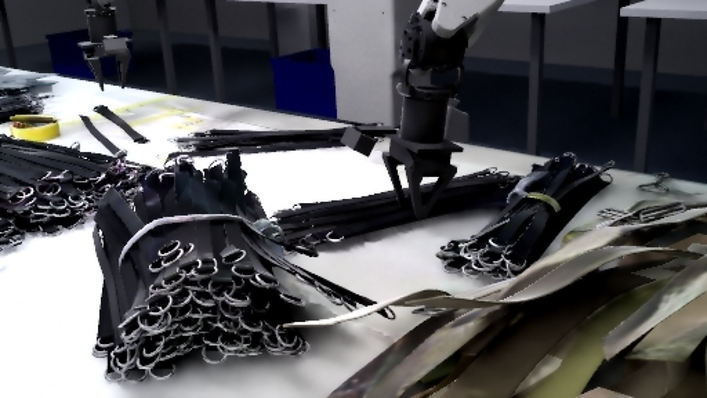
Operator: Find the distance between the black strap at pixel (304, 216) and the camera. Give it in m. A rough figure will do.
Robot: approximately 1.0 m
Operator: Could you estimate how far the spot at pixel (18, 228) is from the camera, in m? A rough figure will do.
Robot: approximately 1.1 m
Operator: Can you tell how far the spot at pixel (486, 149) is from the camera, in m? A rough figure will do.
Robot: approximately 1.3 m
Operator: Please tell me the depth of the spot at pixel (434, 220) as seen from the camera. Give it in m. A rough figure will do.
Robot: approximately 1.0 m
